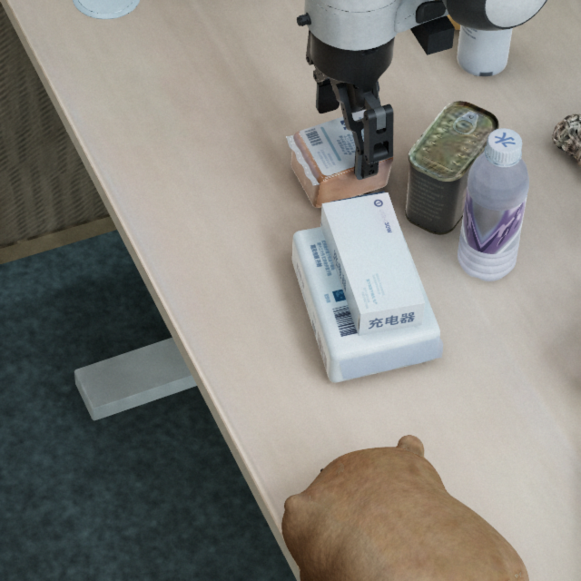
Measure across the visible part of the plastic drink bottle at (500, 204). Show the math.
Physical size ≈ 5.3 cm
Edges: (465, 199), (524, 209)
Size in the image = √((524 - 465)² + (209 - 199)²) = 60 px
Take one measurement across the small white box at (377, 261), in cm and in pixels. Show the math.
Physical size ≈ 6.7 cm
Edges: (337, 275), (408, 252)
Size in the image = √((408 - 337)² + (275 - 252)²) = 75 px
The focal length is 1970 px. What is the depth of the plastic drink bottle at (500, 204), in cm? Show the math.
Depth = focal length × physical size / size in the image = 1970 × 5.3 / 60 = 174.0 cm
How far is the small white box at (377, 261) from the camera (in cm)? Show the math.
Depth = focal length × physical size / size in the image = 1970 × 6.7 / 75 = 176.0 cm
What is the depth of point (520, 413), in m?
1.736
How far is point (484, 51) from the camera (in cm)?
197.1
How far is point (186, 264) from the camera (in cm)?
183.5
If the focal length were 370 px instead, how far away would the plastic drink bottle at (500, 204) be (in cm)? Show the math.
Depth = focal length × physical size / size in the image = 370 × 5.3 / 60 = 32.7 cm
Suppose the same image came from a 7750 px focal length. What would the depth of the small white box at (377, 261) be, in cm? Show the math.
Depth = focal length × physical size / size in the image = 7750 × 6.7 / 75 = 692.3 cm
